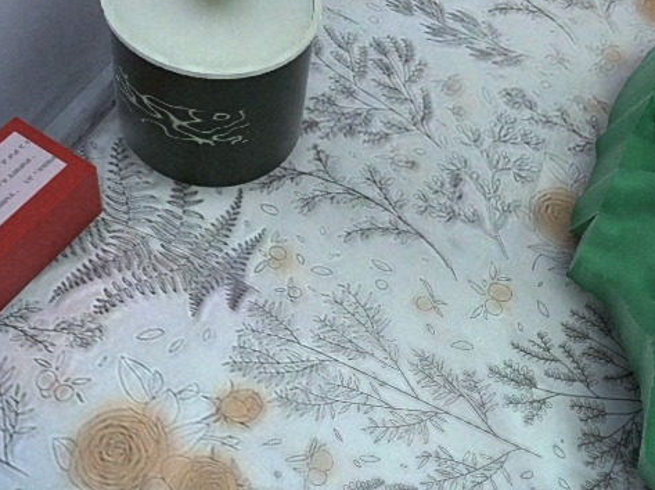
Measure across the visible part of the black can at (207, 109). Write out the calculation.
Real size ≈ 9.6 cm
Edges: (116, 103), (303, 117)
Size in pixels = √((303 - 116)² + (117 - 103)²) = 188 px
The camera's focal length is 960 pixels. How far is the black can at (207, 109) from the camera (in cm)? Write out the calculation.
Distance = focal length · real size / size in pixels = 960 · 9.6 / 188 = 49.0 cm
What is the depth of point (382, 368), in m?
0.47
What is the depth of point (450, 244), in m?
0.53
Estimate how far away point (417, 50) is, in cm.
60.6
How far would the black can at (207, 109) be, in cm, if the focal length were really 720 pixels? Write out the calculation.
Distance = focal length · real size / size in pixels = 720 · 9.6 / 188 = 36.8 cm
